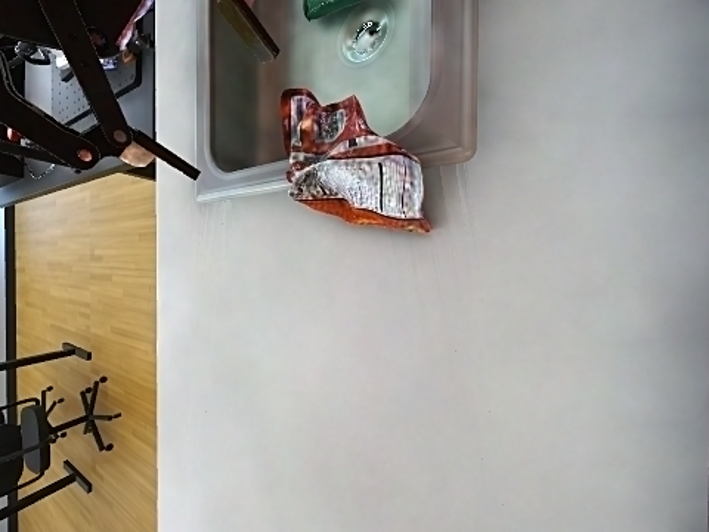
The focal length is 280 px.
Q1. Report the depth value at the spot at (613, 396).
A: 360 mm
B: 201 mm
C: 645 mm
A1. B

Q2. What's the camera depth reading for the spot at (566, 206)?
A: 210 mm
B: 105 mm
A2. A

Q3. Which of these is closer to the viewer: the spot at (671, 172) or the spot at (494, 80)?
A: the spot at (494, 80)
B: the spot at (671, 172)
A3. B

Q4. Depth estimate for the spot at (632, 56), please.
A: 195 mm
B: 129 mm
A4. A

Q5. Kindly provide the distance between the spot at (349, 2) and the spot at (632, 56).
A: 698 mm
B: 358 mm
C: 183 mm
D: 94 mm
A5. B

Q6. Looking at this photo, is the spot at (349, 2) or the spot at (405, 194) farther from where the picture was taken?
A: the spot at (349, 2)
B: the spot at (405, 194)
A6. A

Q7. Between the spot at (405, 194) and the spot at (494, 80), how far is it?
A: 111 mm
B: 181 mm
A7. A

